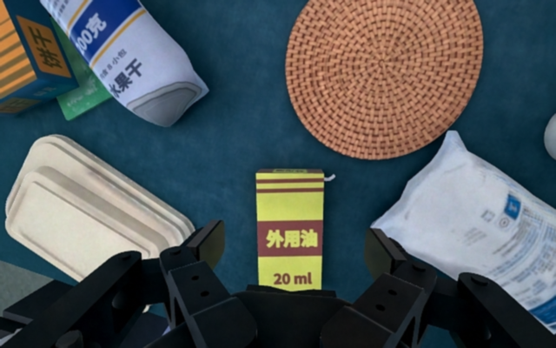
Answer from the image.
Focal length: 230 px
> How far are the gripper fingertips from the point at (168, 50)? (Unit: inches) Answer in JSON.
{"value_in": 6.0}
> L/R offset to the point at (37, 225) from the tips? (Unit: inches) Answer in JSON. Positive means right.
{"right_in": -9.8}
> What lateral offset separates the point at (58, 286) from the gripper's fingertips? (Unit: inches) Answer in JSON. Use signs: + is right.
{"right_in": -13.3}
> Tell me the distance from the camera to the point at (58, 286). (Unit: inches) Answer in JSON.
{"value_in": 13.3}
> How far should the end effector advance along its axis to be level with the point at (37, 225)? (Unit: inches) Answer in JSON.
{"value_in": 2.1}
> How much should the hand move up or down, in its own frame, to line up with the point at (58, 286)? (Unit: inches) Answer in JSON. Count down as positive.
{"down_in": 6.2}
